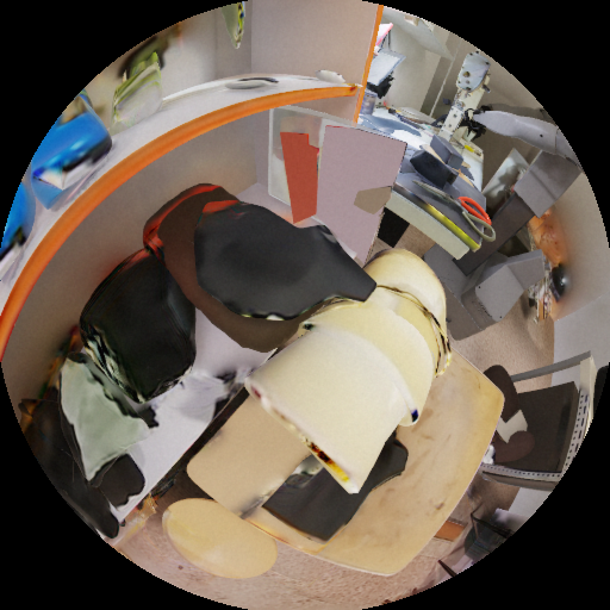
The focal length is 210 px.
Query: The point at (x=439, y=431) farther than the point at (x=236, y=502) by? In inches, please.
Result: 3.0 inches
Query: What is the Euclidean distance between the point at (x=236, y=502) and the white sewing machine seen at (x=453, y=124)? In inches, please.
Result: 47.8 inches
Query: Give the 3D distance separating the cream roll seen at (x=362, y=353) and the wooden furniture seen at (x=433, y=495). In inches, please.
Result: 18.6 inches
